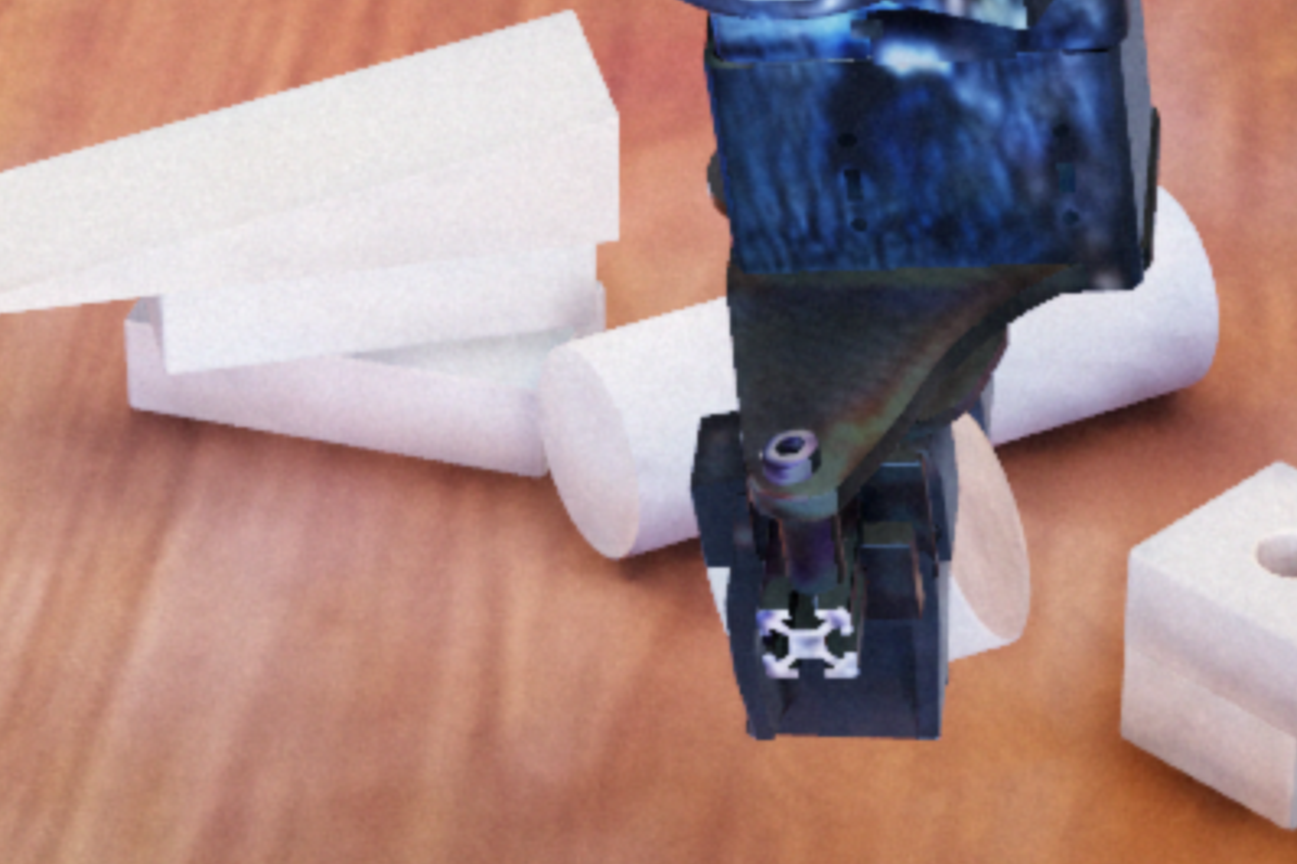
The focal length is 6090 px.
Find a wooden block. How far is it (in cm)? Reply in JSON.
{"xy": [526, 282], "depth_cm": 82.9}
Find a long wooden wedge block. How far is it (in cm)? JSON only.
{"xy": [337, 171], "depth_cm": 81.8}
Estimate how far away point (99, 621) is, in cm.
80.7
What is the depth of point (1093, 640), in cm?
80.2
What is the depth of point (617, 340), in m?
0.81
